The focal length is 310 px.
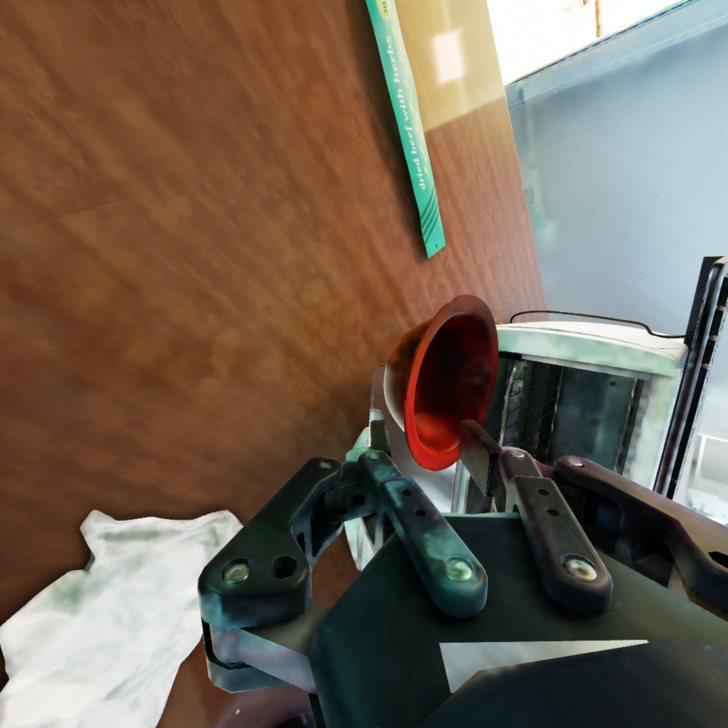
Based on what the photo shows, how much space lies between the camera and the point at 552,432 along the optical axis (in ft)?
1.75

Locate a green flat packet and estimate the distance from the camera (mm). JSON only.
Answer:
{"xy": [399, 75], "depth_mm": 244}

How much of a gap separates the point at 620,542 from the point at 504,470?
0.04 meters

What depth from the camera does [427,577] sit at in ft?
0.21

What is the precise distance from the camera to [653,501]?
0.300ft

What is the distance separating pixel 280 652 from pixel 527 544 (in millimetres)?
62

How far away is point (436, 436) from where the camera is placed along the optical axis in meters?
0.28

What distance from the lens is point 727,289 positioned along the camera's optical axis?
232mm

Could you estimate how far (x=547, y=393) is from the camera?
0.51m

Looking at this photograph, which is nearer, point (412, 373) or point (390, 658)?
point (390, 658)

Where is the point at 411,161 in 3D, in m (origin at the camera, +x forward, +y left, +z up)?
(0.271, -0.042, 0.179)

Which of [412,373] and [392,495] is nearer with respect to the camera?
[392,495]

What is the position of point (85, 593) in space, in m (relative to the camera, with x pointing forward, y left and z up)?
(0.169, 0.153, -0.126)

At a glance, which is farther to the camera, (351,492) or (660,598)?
(351,492)

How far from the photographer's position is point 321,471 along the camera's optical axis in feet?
0.35

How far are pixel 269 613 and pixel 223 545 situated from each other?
0.609ft

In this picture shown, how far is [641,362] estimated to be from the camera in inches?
10.07

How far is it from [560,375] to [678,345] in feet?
0.60
